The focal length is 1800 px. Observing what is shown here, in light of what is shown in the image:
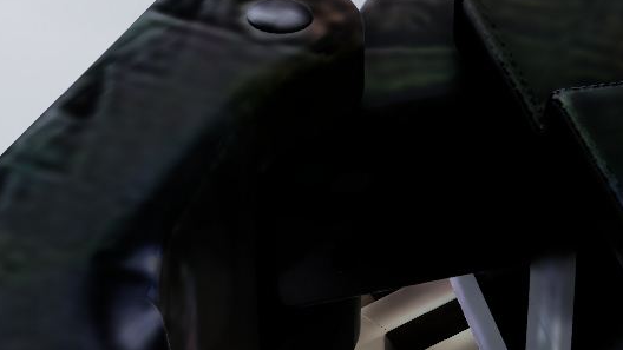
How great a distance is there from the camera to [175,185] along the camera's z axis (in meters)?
0.101

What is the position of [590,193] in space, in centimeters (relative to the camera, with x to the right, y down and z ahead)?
(1.5, 0.1, 9.7)

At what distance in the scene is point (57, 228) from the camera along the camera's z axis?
0.321ft

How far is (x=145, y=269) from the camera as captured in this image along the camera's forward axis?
9.5cm

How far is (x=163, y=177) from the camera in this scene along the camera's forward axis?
0.102 meters

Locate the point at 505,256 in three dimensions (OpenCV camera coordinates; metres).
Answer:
(0.014, 0.006, 0.127)

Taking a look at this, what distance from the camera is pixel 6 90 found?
0.301m

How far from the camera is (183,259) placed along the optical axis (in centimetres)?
10.2

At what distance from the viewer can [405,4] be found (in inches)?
5.11

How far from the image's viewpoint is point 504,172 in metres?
0.123

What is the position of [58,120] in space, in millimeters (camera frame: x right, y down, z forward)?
(-15, -3, 107)

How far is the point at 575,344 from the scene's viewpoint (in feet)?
0.346
